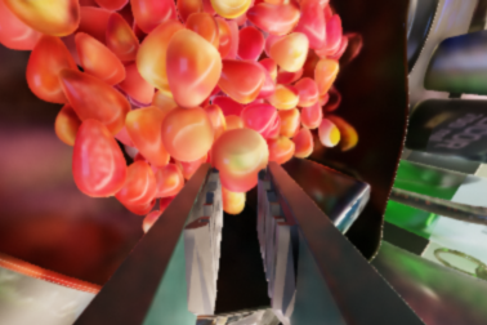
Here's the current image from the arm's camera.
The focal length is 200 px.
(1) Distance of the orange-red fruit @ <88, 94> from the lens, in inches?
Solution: 3.1 inches
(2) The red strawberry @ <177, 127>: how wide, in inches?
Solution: 1.0 inches
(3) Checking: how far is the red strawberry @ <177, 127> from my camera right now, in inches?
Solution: 3.3 inches
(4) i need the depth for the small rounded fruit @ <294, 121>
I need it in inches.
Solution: 6.2 inches
